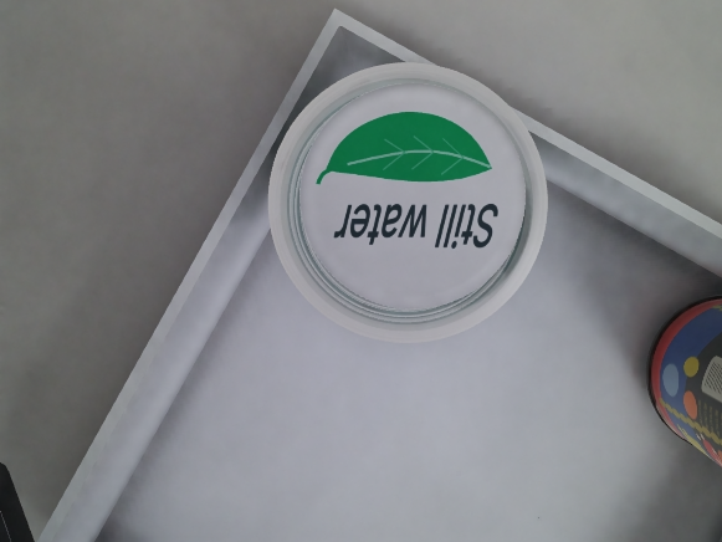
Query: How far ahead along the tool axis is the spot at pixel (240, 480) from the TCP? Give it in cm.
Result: 12.8
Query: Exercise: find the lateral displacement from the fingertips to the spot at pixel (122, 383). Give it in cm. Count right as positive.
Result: -9.8
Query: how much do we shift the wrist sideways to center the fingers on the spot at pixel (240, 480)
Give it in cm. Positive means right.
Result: -5.6
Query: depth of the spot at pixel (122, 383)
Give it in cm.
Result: 31.8
